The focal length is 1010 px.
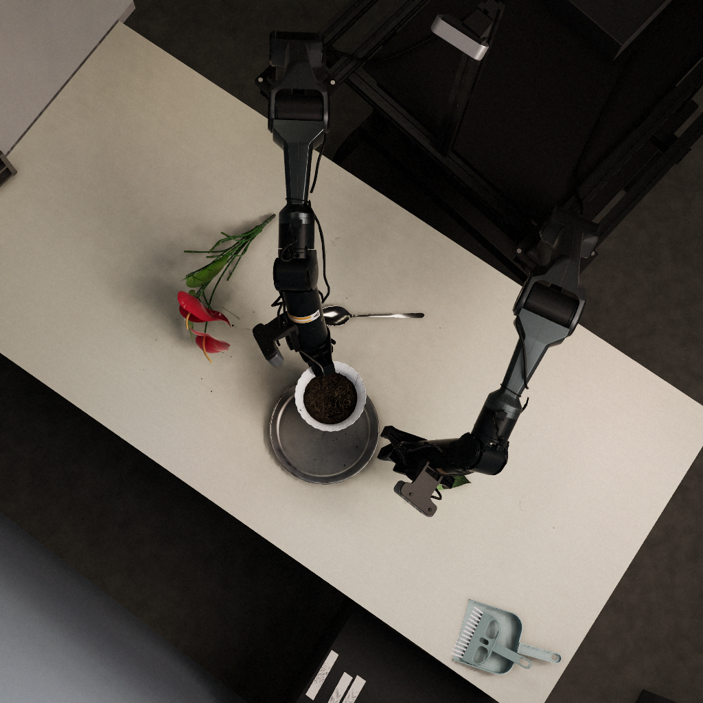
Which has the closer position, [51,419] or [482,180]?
[482,180]

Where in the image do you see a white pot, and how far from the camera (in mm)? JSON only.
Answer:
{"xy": [341, 367], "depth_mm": 1767}

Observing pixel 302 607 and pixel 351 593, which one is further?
pixel 302 607

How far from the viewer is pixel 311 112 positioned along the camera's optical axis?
1.580 metres

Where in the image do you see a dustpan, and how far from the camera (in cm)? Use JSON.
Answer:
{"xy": [506, 623], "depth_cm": 179.7}

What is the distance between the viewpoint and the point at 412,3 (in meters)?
2.028

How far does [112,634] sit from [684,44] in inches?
65.29

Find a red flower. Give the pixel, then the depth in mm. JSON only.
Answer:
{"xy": [210, 345], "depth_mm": 1808}

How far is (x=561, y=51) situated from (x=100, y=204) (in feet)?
3.172

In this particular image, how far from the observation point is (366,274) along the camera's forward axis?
1919 millimetres

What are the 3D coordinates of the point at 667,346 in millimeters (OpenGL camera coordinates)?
(840, 14, -2690)

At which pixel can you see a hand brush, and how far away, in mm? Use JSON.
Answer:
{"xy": [485, 620], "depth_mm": 1787}

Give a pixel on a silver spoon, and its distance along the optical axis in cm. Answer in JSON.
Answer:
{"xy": [334, 312], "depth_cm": 189.6}

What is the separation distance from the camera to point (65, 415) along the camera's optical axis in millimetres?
2591

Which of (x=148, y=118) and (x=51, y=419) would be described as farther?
(x=51, y=419)

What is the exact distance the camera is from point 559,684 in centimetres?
250.5

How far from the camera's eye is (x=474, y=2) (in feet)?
6.759

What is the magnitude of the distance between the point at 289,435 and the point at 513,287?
0.510 meters

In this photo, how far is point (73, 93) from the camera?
1.969 m

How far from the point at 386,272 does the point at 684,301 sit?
1149mm

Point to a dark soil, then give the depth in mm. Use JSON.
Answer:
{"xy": [334, 391], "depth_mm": 1784}

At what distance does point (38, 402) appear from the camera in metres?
2.595

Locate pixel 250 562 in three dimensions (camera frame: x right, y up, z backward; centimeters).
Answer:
(-25.4, -52.9, -253.5)
